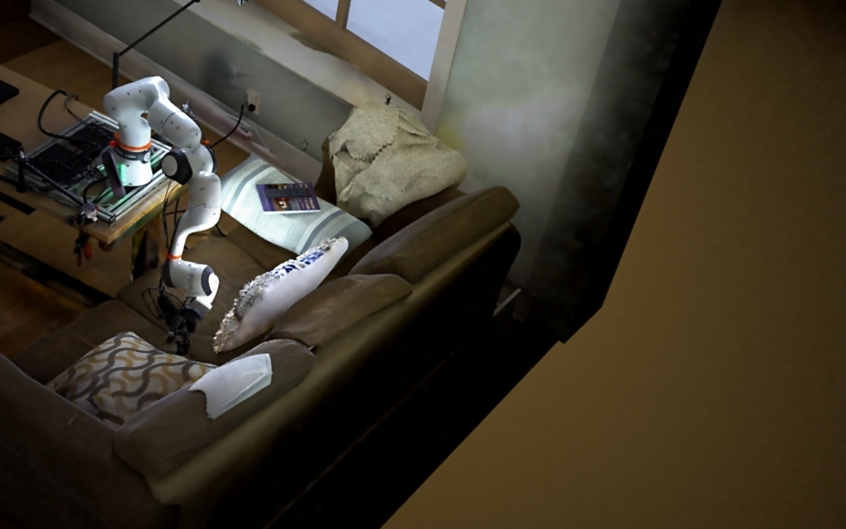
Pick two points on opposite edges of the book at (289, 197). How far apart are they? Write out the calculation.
Actual size ≈ 22.9 cm
Edges: (259, 199), (316, 197)
Apparent size = √((316 - 259)² + (199 - 197)²) = 57 px
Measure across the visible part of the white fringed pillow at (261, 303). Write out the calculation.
Actual size ≈ 57.4 cm
Edges: (214, 336), (348, 243)
Apparent size = √((348 - 214)² + (336 - 243)²) = 163 px
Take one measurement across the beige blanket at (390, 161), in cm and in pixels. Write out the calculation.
Actual size ≈ 45.9 cm
Edges: (363, 104), (410, 203)
Apparent size = √((410 - 363)² + (203 - 104)²) = 110 px
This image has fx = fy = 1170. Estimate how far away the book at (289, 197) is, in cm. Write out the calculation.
Distance from the camera = focal length × actual size / apparent size = 1170 × 22.9 / 57 = 470.1 cm
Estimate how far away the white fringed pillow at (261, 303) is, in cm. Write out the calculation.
Distance from the camera = focal length × actual size / apparent size = 1170 × 57.4 / 163 = 412.0 cm
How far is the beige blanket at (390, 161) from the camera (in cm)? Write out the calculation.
Distance from the camera = focal length × actual size / apparent size = 1170 × 45.9 / 110 = 488.2 cm
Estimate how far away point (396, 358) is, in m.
4.30
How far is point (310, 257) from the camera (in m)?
4.08
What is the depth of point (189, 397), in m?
3.42
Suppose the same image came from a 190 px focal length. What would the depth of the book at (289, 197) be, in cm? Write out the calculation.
Distance from the camera = focal length × actual size / apparent size = 190 × 22.9 / 57 = 76.3 cm
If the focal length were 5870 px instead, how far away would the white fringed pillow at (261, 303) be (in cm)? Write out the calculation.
Distance from the camera = focal length × actual size / apparent size = 5870 × 57.4 / 163 = 2067.1 cm
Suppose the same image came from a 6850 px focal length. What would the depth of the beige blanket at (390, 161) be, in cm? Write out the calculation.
Distance from the camera = focal length × actual size / apparent size = 6850 × 45.9 / 110 = 2858.3 cm
